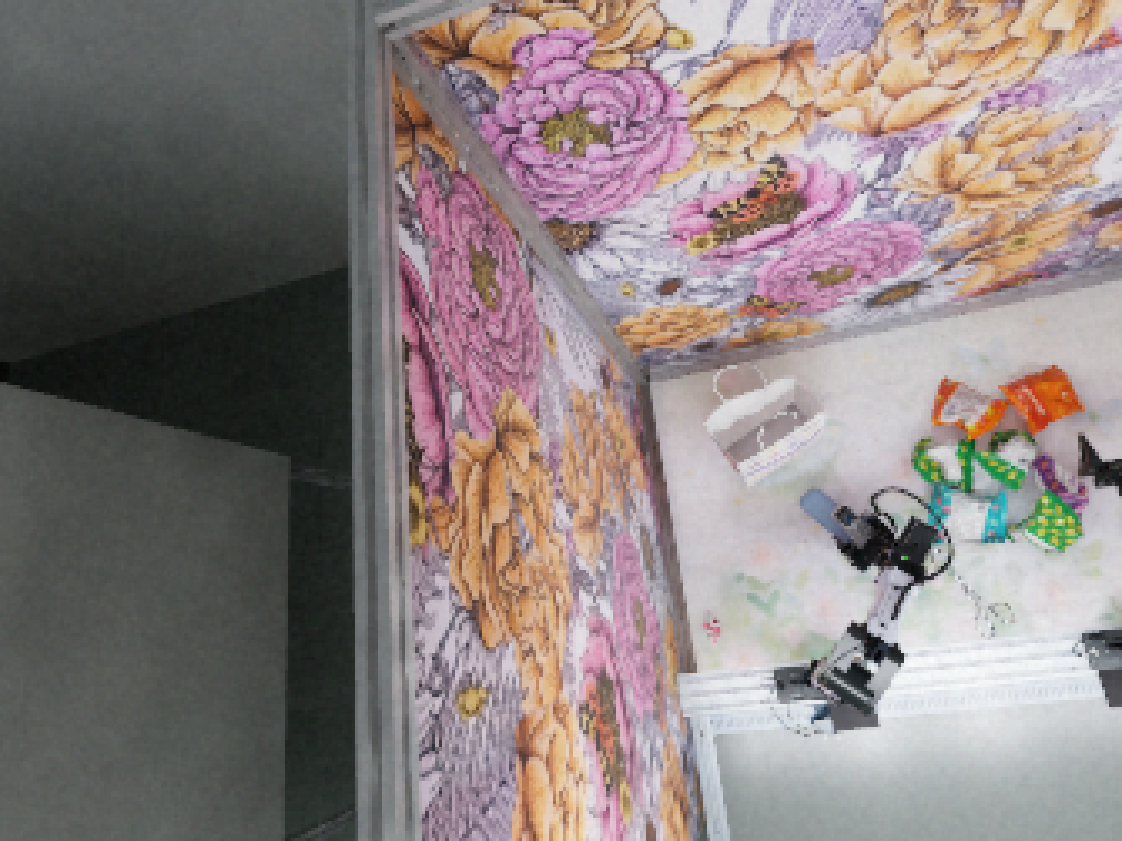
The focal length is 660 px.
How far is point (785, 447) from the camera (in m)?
1.375
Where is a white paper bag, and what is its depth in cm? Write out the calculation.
Position in the image: (755, 443)
Opposite edges: (720, 446), (806, 389)
Size in the image = √((806 - 720)² + (446 - 389)²) = 103 px
True size ≈ 24.3 cm
Distance = focal length · true size / size in the image = 660 · 24.3 / 103 = 155.7 cm
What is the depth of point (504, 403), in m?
0.815
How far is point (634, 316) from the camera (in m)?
1.410
